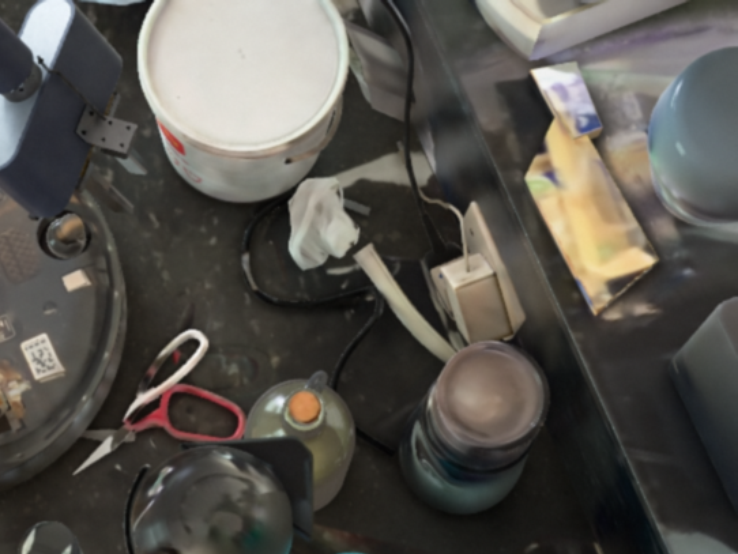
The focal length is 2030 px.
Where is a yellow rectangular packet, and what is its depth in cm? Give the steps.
Position in the image: (603, 214)
Opposite edges: (543, 141), (627, 289)
Span in pixels = sqrt((627 - 543)^2 + (289 - 141)^2) = 170 px
Physical span ≈ 14.2 cm
Distance = focal length * physical span / span in pixels = 2030 * 14.2 / 170 = 169.6 cm
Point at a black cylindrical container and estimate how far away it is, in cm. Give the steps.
Position in the image: (451, 447)
Opposite edges: (421, 400), (528, 453)
Span in pixels = sqrt((528 - 421)^2 + (453 - 400)^2) = 119 px
Physical span ≈ 10.0 cm
Distance = focal length * physical span / span in pixels = 2030 * 10.0 / 119 = 170.6 cm
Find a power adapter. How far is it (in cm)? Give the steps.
Position in the image: (489, 316)
Opposite edges: (452, 307), (502, 292)
Span in pixels = sqrt((502 - 452)^2 + (307 - 292)^2) = 52 px
Physical span ≈ 4.8 cm
Distance = focal length * physical span / span in pixels = 2030 * 4.8 / 52 = 187.4 cm
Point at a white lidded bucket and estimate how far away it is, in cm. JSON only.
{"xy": [294, 164], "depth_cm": 185.2}
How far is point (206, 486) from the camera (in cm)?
151.4
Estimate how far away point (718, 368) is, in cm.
153.1
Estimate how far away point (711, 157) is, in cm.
154.5
